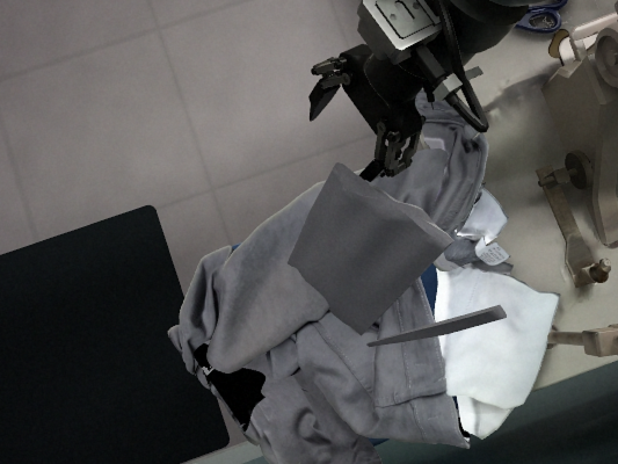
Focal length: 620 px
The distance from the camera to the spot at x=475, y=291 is 765 millimeters.
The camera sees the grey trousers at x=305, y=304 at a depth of 741 millimeters.
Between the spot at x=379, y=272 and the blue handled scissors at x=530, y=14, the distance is 422 millimeters.
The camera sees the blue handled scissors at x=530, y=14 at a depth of 806 millimeters.
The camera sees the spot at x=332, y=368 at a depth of 755 millimeters.
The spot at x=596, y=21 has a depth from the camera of 749 millimeters.
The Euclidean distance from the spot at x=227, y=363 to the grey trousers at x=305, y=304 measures 119 millimeters.
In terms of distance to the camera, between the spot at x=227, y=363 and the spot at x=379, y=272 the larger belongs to the spot at x=227, y=363.
